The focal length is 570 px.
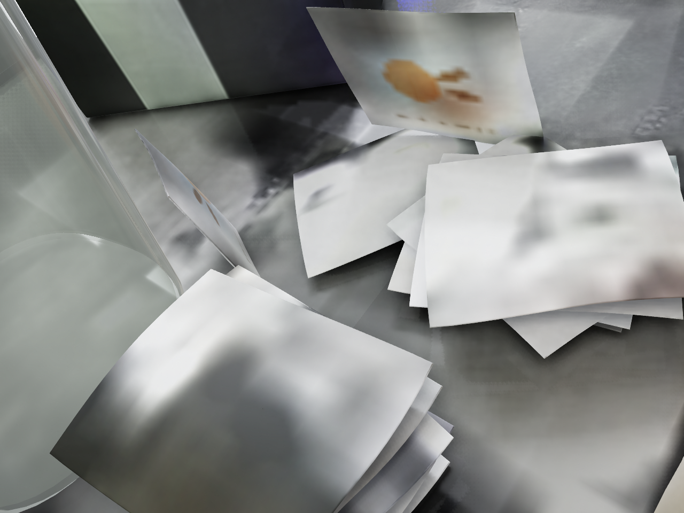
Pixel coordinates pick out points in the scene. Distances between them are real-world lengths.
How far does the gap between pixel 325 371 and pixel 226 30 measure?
0.147 m

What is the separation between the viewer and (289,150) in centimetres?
19.9

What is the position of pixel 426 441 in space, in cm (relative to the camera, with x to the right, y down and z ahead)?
(1.6, 3.5, 10.7)

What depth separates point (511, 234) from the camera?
0.421 ft

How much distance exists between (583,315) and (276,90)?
0.148m

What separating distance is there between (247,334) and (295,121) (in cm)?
11.5

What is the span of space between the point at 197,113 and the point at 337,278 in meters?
0.113

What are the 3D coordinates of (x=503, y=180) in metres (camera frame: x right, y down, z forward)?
(0.040, -0.019, 0.140)

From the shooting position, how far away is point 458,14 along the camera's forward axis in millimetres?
131

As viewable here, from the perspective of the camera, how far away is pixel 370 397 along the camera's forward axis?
0.101 m

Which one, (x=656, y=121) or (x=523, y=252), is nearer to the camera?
(x=523, y=252)

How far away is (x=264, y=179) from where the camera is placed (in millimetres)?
194

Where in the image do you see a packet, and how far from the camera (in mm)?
(261,364), 110 mm

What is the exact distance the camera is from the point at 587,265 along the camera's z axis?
0.118 m

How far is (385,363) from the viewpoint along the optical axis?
10.5 cm

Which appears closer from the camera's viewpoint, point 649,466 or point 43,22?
point 649,466

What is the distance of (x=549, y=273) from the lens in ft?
0.389

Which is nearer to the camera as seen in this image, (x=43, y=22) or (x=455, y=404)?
(x=455, y=404)
